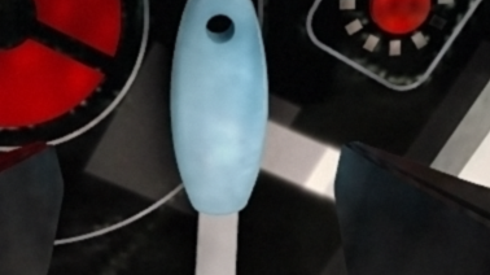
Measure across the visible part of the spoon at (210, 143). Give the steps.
Real size ~ 1.8 cm
Edges: (174, 143), (264, 143)
Size in pixels = 264 - 174 = 90 px
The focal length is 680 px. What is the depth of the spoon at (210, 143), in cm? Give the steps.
Distance from the camera = focal length * real size / size in pixels = 680 * 1.8 / 90 = 13.6 cm
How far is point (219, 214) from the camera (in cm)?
14.1
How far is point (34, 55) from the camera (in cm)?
13.9
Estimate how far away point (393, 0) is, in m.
0.133
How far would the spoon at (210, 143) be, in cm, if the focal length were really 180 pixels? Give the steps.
Distance from the camera = focal length * real size / size in pixels = 180 * 1.8 / 90 = 3.6 cm
